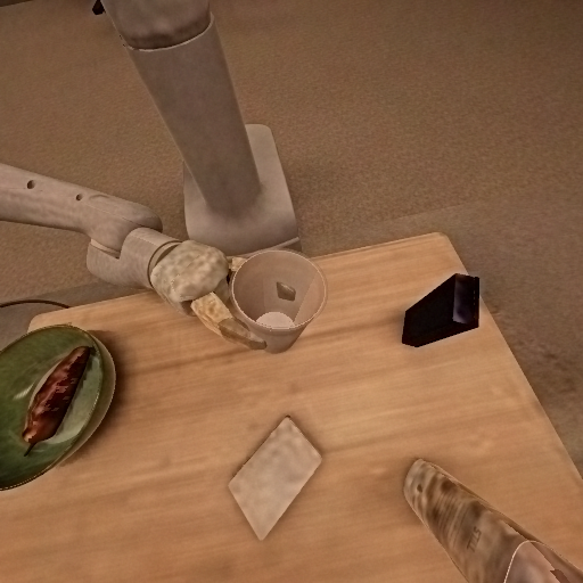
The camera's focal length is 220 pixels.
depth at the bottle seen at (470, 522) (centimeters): 17
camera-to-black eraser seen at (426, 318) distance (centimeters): 28
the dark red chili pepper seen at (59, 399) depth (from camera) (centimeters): 32
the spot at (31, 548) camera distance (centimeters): 29
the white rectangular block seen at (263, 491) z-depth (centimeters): 27
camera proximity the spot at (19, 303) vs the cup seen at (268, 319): cup seen at (268, 319)
